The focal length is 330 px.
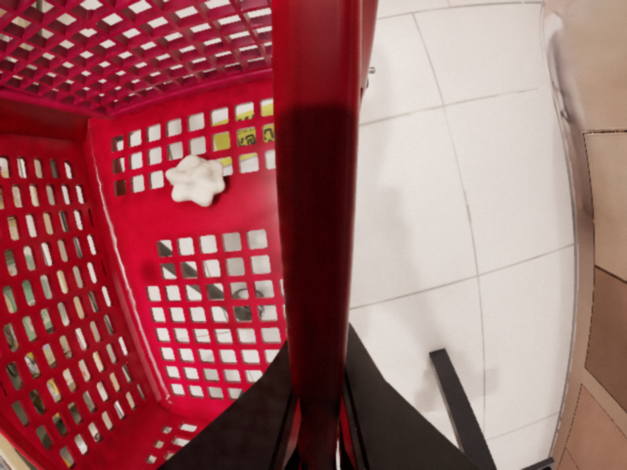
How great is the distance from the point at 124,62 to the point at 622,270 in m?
0.866

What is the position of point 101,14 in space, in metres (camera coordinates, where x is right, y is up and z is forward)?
(-0.133, 0.139, 0.140)

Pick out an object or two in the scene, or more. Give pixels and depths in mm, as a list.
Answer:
- red shopping cart (324,58): 26 mm

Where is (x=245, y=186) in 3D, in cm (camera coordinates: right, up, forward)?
(-6.6, 4.7, 30.8)

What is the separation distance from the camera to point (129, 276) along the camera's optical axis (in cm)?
33.6

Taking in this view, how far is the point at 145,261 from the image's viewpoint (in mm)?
331

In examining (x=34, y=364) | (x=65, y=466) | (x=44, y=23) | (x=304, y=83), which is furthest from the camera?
(x=34, y=364)

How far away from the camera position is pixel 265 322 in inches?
12.65

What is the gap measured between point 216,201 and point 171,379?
226mm

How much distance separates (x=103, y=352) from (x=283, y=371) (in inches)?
12.44

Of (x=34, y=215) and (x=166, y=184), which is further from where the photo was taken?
(x=166, y=184)

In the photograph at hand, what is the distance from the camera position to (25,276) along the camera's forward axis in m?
0.206

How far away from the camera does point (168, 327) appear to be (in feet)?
1.105

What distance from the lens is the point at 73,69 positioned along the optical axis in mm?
195

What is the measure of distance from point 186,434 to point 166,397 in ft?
0.207

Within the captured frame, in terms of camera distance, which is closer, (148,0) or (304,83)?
(304,83)

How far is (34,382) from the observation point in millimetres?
184

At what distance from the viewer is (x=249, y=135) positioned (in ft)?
2.170
